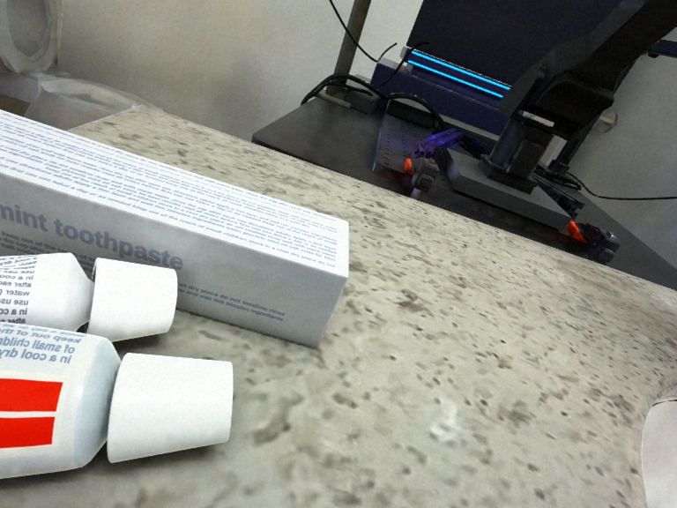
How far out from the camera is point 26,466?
0.062 m

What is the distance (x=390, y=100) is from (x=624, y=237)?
0.471 metres

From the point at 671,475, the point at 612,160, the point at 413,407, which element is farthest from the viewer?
the point at 612,160

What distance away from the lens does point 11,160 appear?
10.0 centimetres

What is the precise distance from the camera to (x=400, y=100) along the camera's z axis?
0.795 meters

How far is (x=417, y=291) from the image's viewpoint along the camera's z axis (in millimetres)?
173

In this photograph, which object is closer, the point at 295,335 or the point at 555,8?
the point at 295,335

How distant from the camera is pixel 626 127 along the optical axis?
3.817 ft

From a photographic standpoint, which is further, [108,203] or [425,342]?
[425,342]

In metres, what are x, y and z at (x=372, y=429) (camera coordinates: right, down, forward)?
(0.009, 0.046, 0.104)

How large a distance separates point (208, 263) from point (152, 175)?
35mm

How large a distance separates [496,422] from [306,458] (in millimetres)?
64

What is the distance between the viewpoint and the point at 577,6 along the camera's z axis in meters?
0.806

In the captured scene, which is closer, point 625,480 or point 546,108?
point 625,480

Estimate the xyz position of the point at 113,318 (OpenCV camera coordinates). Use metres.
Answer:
(-0.049, 0.014, 0.087)

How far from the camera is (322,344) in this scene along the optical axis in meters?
0.125

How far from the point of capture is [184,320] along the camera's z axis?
4.48 inches

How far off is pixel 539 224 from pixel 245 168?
384 mm

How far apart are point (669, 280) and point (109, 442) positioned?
0.632 m

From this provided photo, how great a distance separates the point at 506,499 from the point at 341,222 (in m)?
0.090

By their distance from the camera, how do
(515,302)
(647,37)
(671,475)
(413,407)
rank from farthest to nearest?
(647,37) → (671,475) → (515,302) → (413,407)

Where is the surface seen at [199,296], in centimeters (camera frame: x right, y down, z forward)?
(-4.0, 1.2, 11.2)

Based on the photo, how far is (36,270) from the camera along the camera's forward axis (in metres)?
0.083
